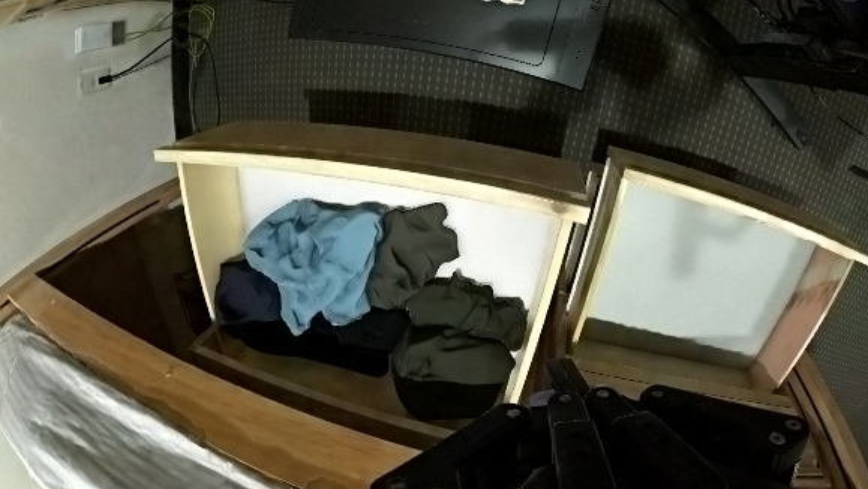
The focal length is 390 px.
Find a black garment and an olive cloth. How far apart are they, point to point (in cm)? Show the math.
Black garment: at (380, 330), depth ~ 63.6 cm
Olive cloth: at (450, 345), depth ~ 61.7 cm
Gap across the image ~ 12.1 cm
Depth gap = 63.6 - 61.7 = 1.9 cm
Straight-line distance = sqrt(gap across the image**2 + depth gap**2) = sqrt(12.1**2 + 1.9**2) = 12.2 cm
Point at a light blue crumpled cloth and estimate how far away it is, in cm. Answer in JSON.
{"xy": [326, 258], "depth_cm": 57.0}
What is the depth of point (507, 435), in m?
0.109
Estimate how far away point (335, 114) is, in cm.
107.5
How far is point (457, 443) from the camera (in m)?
0.103
